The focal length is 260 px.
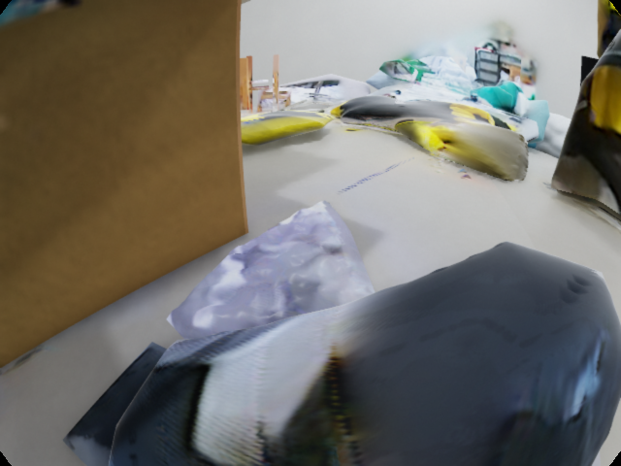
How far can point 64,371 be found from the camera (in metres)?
0.11

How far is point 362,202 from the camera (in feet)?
1.16

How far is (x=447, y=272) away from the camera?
0.17m

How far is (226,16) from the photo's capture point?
0.517ft

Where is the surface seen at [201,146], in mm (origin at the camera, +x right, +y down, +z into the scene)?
(-91, -72, 196)

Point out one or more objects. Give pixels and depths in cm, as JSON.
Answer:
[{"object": "yellow black bag", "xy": [432, 123], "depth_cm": 72.1}]

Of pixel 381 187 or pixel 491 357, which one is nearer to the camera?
pixel 491 357

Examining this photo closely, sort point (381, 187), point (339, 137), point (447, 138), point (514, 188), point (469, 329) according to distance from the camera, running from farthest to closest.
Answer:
point (339, 137) > point (447, 138) > point (514, 188) > point (381, 187) > point (469, 329)

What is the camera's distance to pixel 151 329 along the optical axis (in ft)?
0.51

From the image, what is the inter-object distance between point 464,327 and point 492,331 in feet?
0.05

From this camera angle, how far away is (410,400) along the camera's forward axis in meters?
0.08

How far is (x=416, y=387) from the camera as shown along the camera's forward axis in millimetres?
87

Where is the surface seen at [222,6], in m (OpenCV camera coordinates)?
(-0.072, -0.187, 0.150)

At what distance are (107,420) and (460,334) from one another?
19.6cm

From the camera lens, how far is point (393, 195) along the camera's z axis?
379mm

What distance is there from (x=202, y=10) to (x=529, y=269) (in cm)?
31.7

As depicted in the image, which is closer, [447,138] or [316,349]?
[316,349]

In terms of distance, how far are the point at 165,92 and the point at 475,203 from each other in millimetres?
441
